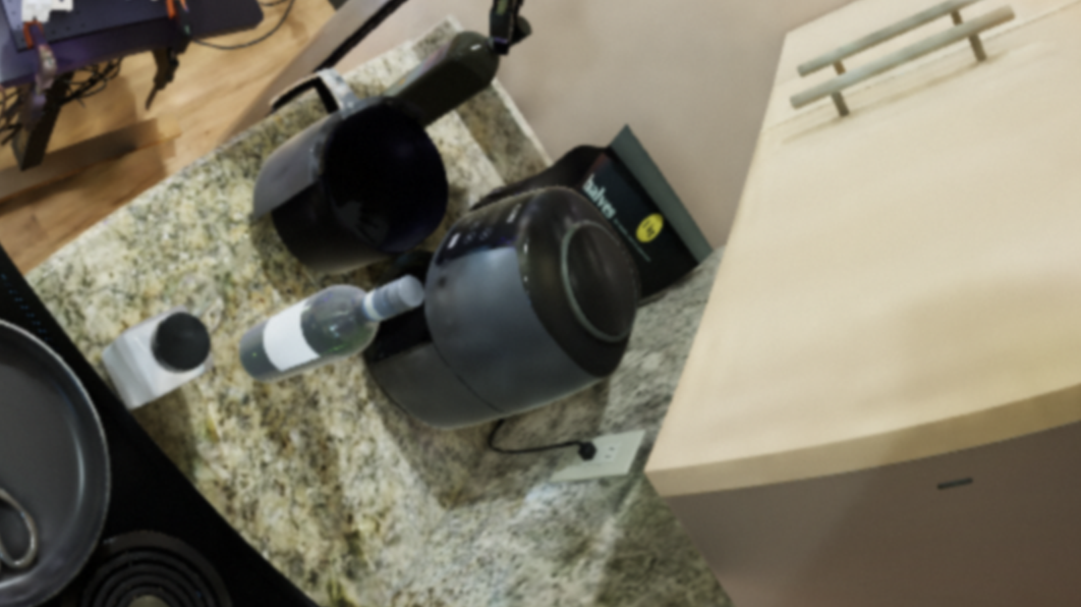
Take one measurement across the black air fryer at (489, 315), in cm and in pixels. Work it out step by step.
True size: about 37.9 cm
Endpoints: (364, 366), (631, 259)
Size in pixels = sqrt((631 - 364)^2 + (366 - 259)^2) = 288 px
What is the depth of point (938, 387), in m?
0.20
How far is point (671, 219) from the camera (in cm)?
101.6
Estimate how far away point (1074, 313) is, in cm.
17.4
